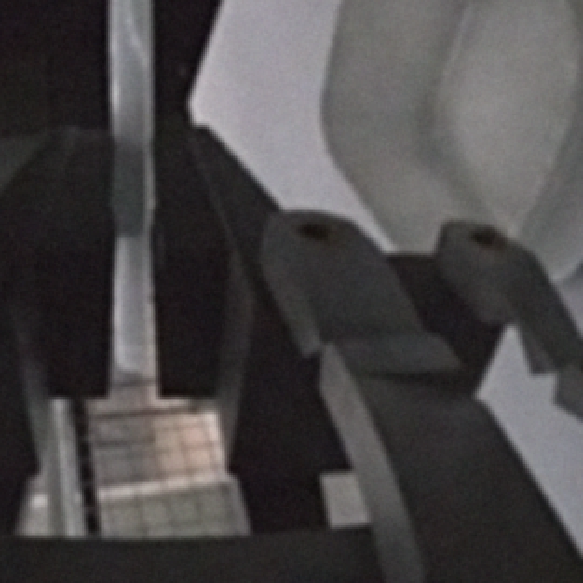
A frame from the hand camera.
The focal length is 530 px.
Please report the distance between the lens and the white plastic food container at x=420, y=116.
0.253 m.
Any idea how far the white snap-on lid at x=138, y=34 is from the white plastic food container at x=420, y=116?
0.196 m.
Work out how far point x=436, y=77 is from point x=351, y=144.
0.058 m.
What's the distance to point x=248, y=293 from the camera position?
0.049 m.
